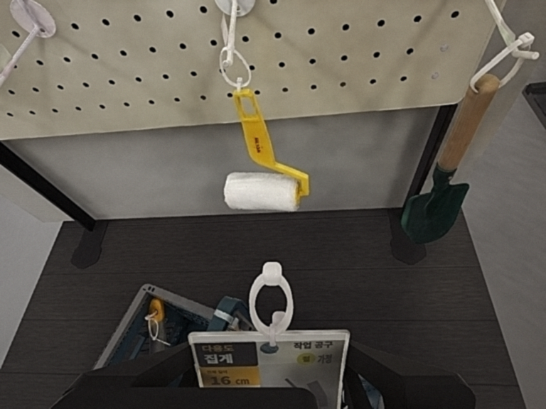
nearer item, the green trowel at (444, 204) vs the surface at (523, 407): The green trowel at (444, 204)
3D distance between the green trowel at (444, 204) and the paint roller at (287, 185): 16cm
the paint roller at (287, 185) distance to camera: 34cm
